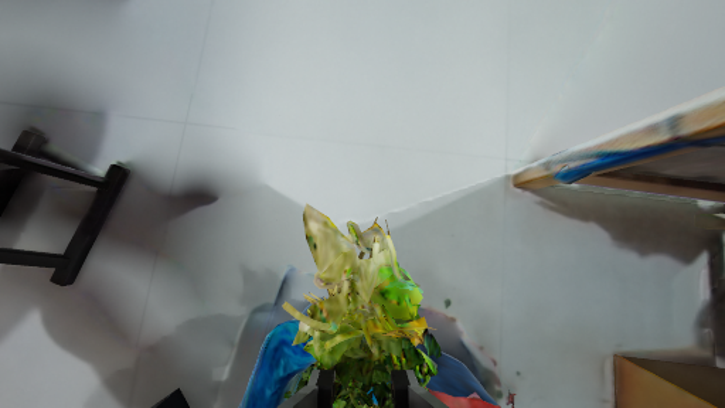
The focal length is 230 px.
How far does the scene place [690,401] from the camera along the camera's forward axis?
15.04 inches

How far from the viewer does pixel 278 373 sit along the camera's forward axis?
0.933 feet

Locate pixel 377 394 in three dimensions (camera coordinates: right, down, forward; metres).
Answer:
(0.017, 0.223, 0.264)

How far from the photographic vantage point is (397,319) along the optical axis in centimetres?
16.3

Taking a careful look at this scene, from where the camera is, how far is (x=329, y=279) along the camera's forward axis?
147 mm

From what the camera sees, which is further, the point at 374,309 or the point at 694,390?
the point at 694,390

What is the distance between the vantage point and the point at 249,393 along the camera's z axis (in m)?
0.296

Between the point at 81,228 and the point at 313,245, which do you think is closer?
the point at 313,245

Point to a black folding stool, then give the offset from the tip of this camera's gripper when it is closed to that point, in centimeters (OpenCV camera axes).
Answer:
(10, 163), offset (-67.6, -19.3, 28.4)

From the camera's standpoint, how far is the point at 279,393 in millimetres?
287

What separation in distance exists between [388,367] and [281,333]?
0.193 m

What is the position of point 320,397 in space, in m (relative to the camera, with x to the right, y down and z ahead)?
(-0.024, 0.111, 0.130)

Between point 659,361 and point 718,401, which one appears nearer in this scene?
point 718,401

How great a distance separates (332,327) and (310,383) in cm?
3.1

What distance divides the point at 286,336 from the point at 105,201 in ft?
1.853

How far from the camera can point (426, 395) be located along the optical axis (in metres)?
0.121

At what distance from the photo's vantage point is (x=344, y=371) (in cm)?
20.6

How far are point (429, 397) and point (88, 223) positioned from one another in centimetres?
77.0
